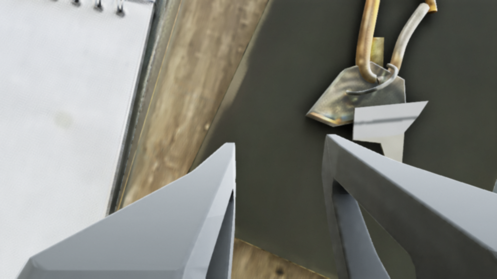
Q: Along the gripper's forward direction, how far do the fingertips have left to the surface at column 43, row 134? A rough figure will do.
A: 9 centimeters
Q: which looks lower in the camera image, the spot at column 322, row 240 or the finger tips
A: the spot at column 322, row 240
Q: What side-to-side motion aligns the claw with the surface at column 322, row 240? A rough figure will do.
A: 3 centimeters to the right
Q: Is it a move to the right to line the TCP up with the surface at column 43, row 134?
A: nope
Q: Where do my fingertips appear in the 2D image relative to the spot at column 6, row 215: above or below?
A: above
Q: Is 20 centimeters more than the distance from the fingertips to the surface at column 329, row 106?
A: yep
